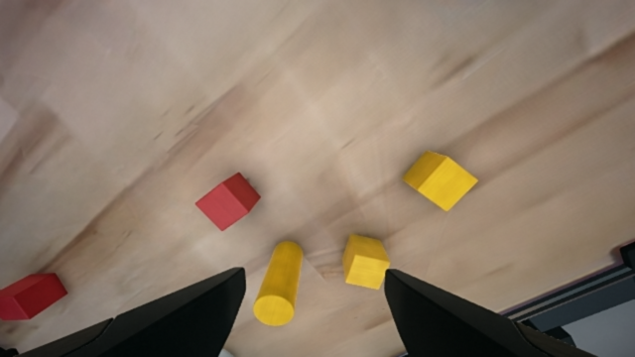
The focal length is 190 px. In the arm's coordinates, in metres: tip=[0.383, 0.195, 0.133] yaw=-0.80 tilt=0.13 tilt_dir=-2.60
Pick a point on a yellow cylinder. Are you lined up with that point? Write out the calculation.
Yellow cylinder: at (275, 298)
Where the gripper would land: (319, 186)
Error right in the picture ≈ -0.029 m
Error up in the picture ≈ -0.060 m
Picture right, in the arm's axes = (cos(yaw), sin(yaw)) = (cos(-0.80), sin(-0.80)) = (0.697, -0.717)
Picture up, in the arm's axes = (-sin(yaw), cos(yaw)) = (0.717, 0.697)
Move = error right × picture right + error up × picture up = -0.029 × (0.697, -0.717) + (-0.060) × (0.717, 0.697) = (-0.063, -0.021) m
New position = tip + move = (0.383, 0.195) + (-0.063, -0.021) = (0.320, 0.174) m
Length of the move = √((-0.063)² + (-0.021)²) = 0.066 m
Lined up (within 0.02 m)? 0.066 ≥ 0.02, so no
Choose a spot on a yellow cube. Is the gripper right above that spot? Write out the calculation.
Yellow cube: at (433, 179)
Where the gripper would land: (319, 186)
Error right in the picture ≈ 0.080 m
Error up in the picture ≈ 0.017 m
Picture right, in the arm's axes = (cos(yaw), sin(yaw)) = (cos(-0.80), sin(-0.80)) = (0.697, -0.717)
Picture up, in the arm's axes = (-sin(yaw), cos(yaw)) = (0.717, 0.697)
Move = error right × picture right + error up × picture up = 0.080 × (0.697, -0.717) + 0.017 × (0.717, 0.697) = (0.068, -0.046) m
New position = tip + move = (0.383, 0.195) + (0.068, -0.046) = (0.451, 0.149) m
Length of the move = √(0.068² + (-0.046)²) = 0.082 m
Lined up (within 0.02 m)? 0.082 ≥ 0.02, so no
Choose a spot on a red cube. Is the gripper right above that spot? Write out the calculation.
Red cube: at (14, 305)
Where the gripper would land: (319, 186)
Error right in the picture ≈ -0.290 m
Error up in the picture ≈ -0.115 m
Picture right, in the arm's axes = (cos(yaw), sin(yaw)) = (cos(-0.80), sin(-0.80)) = (0.697, -0.717)
Picture up, in the arm's axes = (-sin(yaw), cos(yaw)) = (0.717, 0.697)
Move = error right × picture right + error up × picture up = -0.290 × (0.697, -0.717) + (-0.115) × (0.717, 0.697) = (-0.285, 0.128) m
New position = tip + move = (0.383, 0.195) + (-0.285, 0.128) = (0.098, 0.323) m
Length of the move = √((-0.285)² + 0.128²) = 0.312 m
Lined up (within 0.02 m)? 0.312 ≥ 0.02, so no
